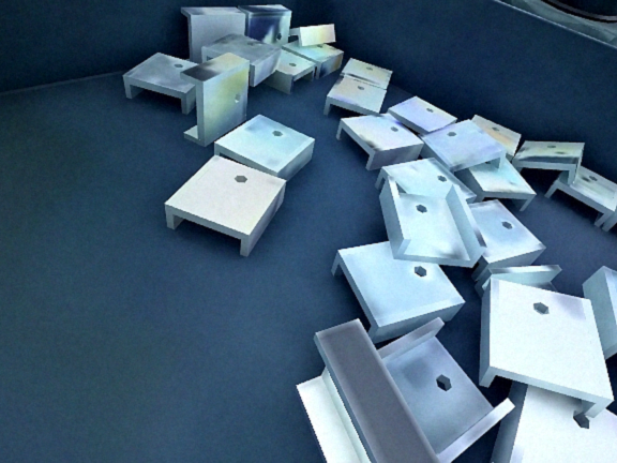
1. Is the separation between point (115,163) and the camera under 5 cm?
No
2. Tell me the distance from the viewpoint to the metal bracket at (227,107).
Close to 8.7 cm.
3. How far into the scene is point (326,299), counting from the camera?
6.2 cm from the camera.
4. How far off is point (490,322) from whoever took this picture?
Approximately 5.4 cm.
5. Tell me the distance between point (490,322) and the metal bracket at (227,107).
Roughly 7.0 cm.
